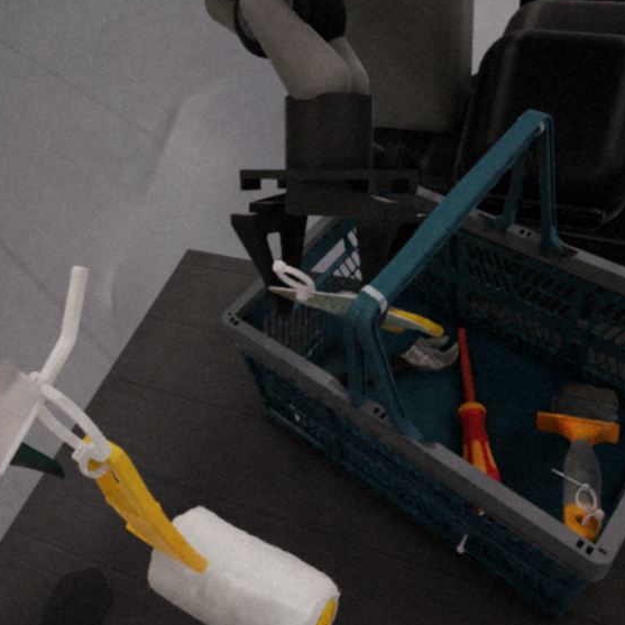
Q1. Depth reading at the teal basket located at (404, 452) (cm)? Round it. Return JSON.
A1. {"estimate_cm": 40}

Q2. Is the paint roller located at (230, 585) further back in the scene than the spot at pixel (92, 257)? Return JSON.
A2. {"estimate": false}

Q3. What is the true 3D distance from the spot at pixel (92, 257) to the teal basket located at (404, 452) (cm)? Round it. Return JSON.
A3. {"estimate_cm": 183}

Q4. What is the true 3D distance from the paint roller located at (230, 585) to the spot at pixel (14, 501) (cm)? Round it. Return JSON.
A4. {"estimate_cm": 151}

